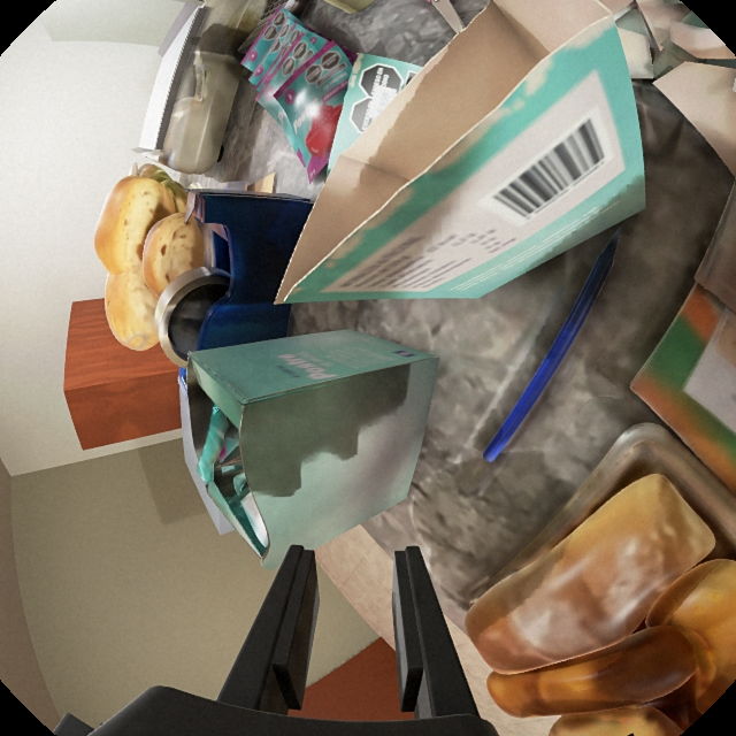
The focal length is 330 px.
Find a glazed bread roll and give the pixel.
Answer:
(628, 566)

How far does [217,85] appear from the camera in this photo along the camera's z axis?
1.058 ft

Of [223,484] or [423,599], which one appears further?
[223,484]

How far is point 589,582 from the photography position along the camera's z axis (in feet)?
0.313

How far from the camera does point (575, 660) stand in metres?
0.098

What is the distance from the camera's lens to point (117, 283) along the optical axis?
0.399 meters

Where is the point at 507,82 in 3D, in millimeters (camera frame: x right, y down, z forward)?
(68, -139, 109)

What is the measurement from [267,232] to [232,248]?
32 millimetres

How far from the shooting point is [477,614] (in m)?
0.137

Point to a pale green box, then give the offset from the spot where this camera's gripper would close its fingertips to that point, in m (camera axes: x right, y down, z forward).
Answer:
(316,464), offset (-0.019, -0.019, 0.059)

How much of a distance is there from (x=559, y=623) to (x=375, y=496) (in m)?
0.132

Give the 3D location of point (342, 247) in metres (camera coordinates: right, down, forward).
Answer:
(-0.006, -0.026, 0.069)

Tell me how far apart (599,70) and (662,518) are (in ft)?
0.507

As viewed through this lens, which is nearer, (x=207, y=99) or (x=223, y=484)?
(x=223, y=484)

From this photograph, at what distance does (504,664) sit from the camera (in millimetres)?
111

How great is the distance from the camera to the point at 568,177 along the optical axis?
6.4 centimetres

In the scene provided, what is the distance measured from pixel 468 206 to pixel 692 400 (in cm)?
12.6

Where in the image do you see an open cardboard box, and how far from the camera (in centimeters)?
[419,209], 6.2 centimeters

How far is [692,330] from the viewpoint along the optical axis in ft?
0.290

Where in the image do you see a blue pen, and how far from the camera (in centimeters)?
[500, 438], 16.8 centimeters

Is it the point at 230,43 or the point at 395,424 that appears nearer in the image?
the point at 395,424
